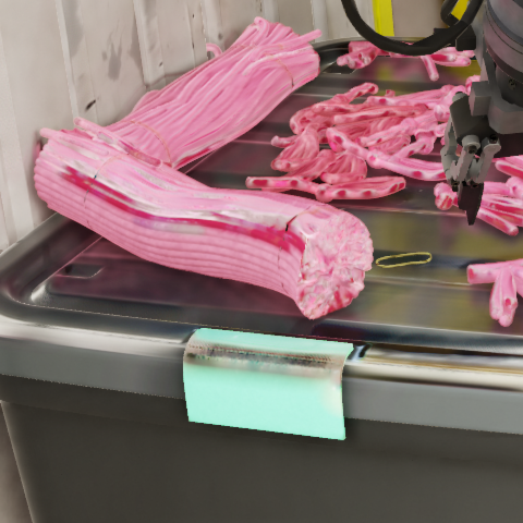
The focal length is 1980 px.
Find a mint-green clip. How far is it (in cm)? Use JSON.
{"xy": [244, 366], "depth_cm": 119.8}
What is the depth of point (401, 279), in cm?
131.2
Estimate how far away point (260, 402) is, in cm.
120.1
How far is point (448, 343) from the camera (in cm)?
121.4
